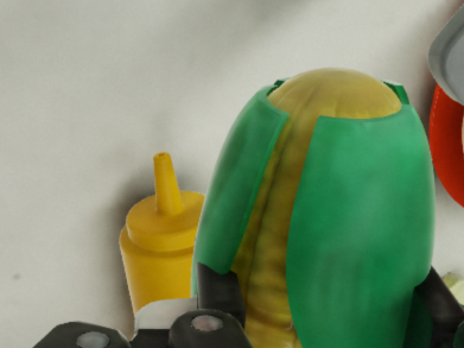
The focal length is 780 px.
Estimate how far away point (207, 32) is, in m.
0.238
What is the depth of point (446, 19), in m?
0.256
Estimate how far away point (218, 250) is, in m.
0.147
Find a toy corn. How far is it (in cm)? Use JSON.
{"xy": [280, 207], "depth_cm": 13.8}
